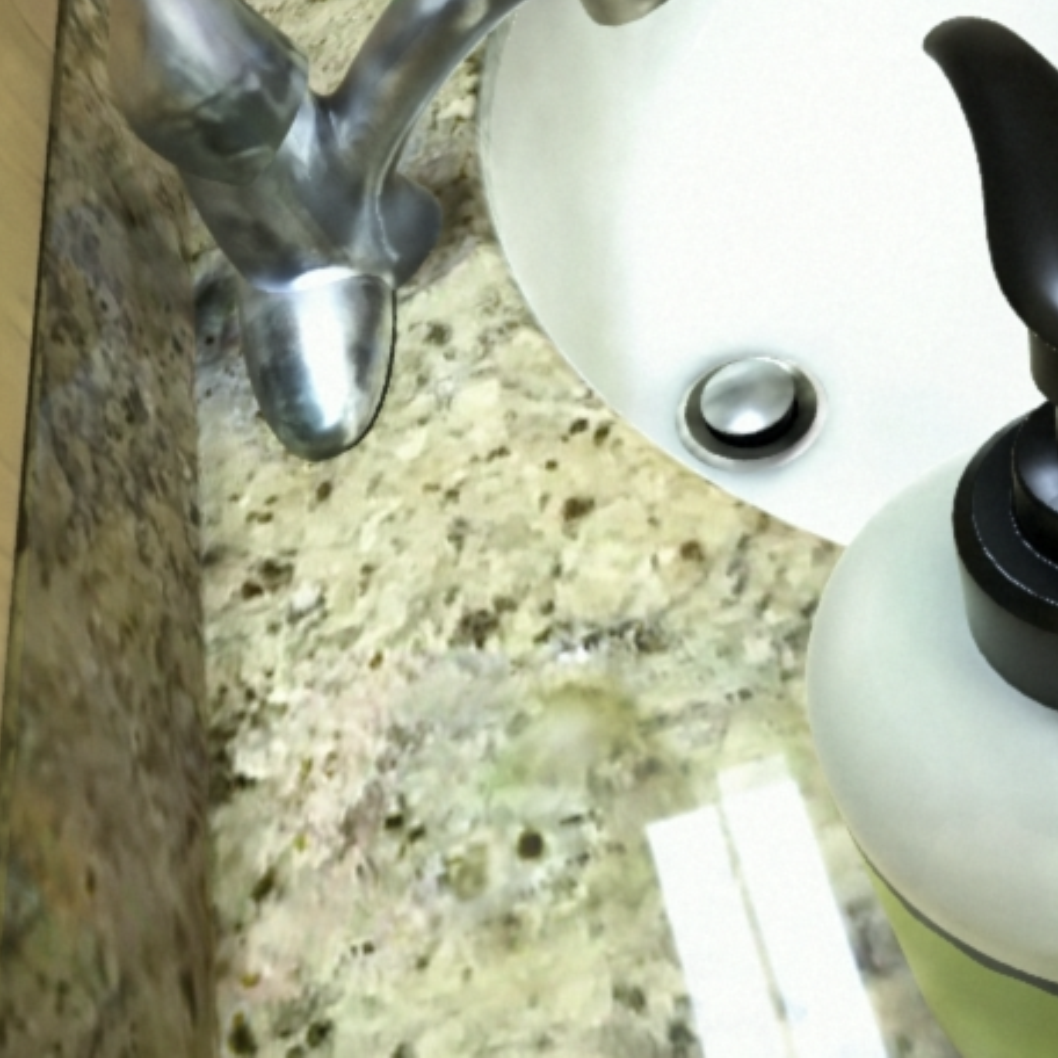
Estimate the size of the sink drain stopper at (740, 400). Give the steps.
Physical size: about 3.6 cm
Edges: (700, 400), (792, 400)
Apparent size = 792 - 700 = 92 px
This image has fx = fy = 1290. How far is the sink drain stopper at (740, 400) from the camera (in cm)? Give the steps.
Depth = focal length * physical size / apparent size = 1290 * 3.6 / 92 = 50.5 cm
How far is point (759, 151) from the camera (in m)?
0.556
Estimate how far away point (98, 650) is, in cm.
29.8
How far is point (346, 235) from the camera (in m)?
0.378
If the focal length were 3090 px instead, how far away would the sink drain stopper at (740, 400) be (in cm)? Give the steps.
Depth = focal length * physical size / apparent size = 3090 * 3.6 / 92 = 120.9 cm
